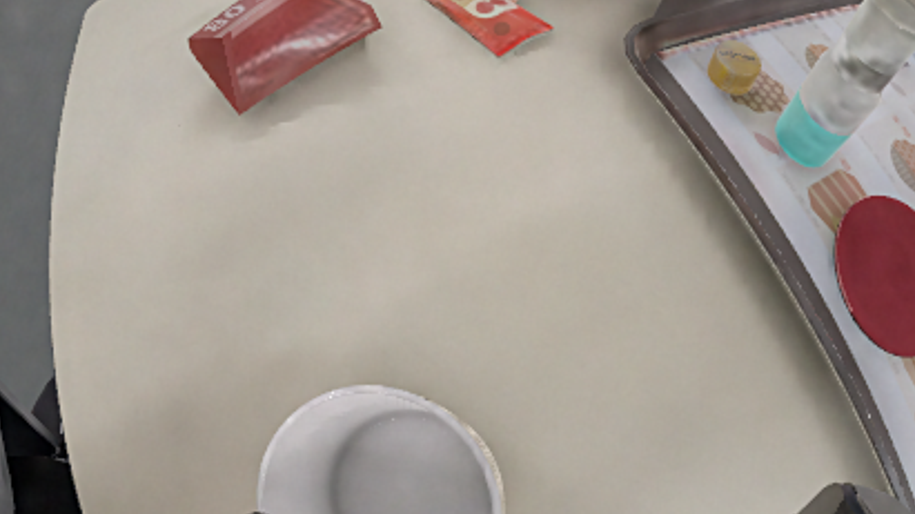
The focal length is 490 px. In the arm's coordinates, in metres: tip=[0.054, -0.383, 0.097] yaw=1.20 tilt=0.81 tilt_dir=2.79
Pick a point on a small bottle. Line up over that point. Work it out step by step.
Small bottle: at (809, 112)
Where the gripper would land: (531, 472)
Gap right in the image ~ 0.137 m
Gap up in the image ~ 0.154 m
Image right, in the arm's axes = (cos(yaw), sin(yaw)) = (cos(1.20), sin(1.20)) = (0.362, 0.932)
Image up, in the arm's axes = (-sin(yaw), cos(yaw)) = (-0.932, 0.362)
Move = gap right * image right + gap up * image up = 0.137 * (0.362, 0.932) + 0.154 * (-0.932, 0.362) = (-0.094, 0.183) m
Target = tip + move = (0.054, -0.383) + (-0.094, 0.183) = (-0.040, -0.200) m
Distance to move = sqrt((-0.094)**2 + 0.183**2) = 0.206 m
Lined up before moving (within 0.02 m)? 0.206 >= 0.02, so no
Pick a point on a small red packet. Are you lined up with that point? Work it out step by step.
Small red packet: at (488, 14)
Where the gripper would land: (531, 472)
Gap right in the image ~ -0.022 m
Gap up in the image ~ 0.244 m
Image right, in the arm's axes = (cos(yaw), sin(yaw)) = (cos(1.20), sin(1.20)) = (0.362, 0.932)
Image up, in the arm's axes = (-sin(yaw), cos(yaw)) = (-0.932, 0.362)
Move = gap right * image right + gap up * image up = -0.022 * (0.362, 0.932) + 0.244 * (-0.932, 0.362) = (-0.235, 0.068) m
Target = tip + move = (0.054, -0.383) + (-0.235, 0.068) = (-0.181, -0.315) m
Distance to move = sqrt((-0.235)**2 + 0.068**2) = 0.245 m
Lined up (within 0.02 m)? 0.245 >= 0.02, so no
